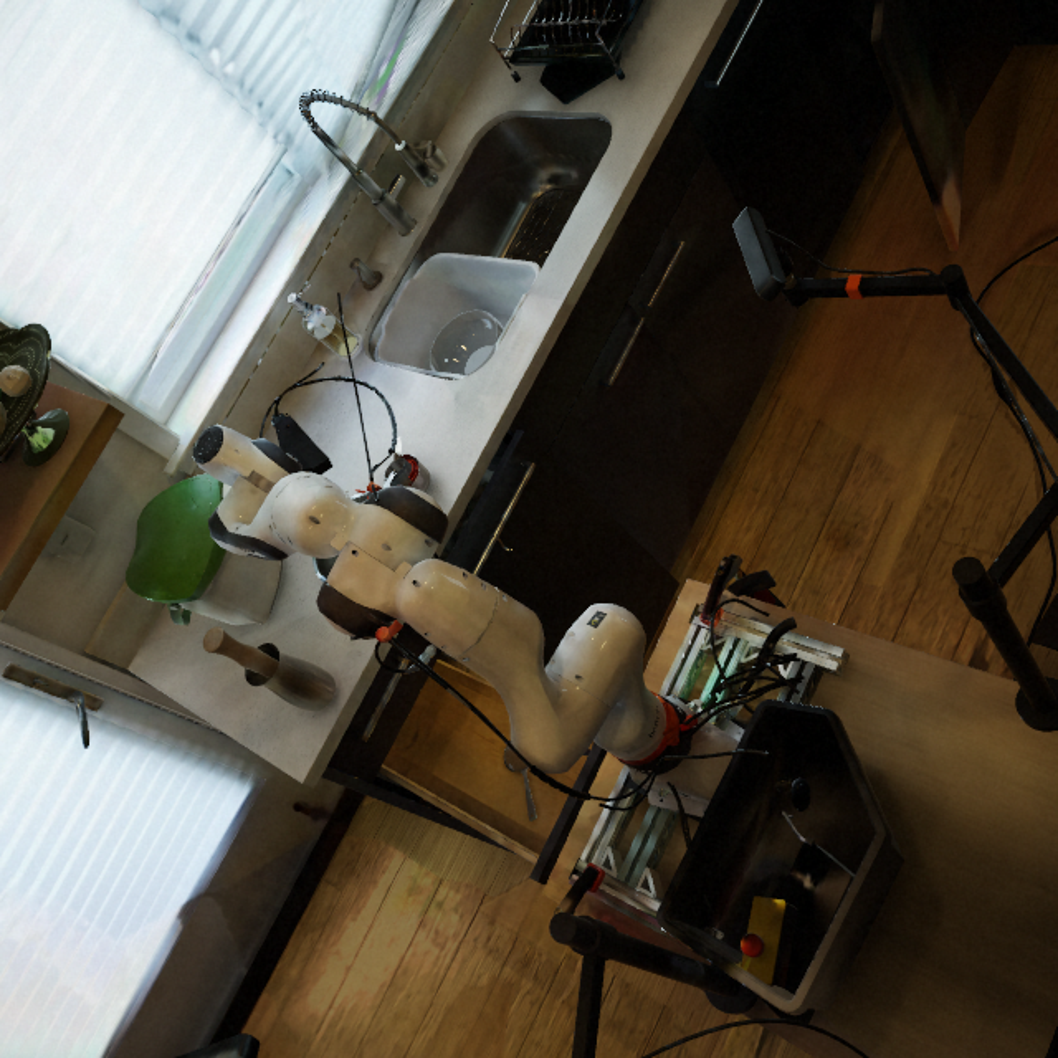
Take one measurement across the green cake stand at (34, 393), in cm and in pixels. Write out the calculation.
True size ≈ 24.9 cm
Edges: (34, 322), (34, 467)
Size in pixels = 467 − 322 = 145 px
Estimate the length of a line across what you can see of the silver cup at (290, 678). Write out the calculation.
True size ≈ 8.1 cm
Edges: (281, 698), (301, 658)
Size in pixels = √((301 − 281)² + (698 − 658)²) = 45 px
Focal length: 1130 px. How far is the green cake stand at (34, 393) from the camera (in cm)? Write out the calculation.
Depth = focal length × true size / size in pixels = 1130 × 24.9 / 145 = 194.0 cm
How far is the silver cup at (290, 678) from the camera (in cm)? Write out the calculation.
Depth = focal length × true size / size in pixels = 1130 × 8.1 / 45 = 203.4 cm
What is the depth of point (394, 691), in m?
2.19
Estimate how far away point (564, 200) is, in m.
2.71
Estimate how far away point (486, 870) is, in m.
2.83
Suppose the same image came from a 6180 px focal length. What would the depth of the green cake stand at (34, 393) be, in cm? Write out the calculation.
Depth = focal length × true size / size in pixels = 6180 × 24.9 / 145 = 1061.3 cm
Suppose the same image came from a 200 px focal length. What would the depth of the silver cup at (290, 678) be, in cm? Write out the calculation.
Depth = focal length × true size / size in pixels = 200 × 8.1 / 45 = 36.0 cm
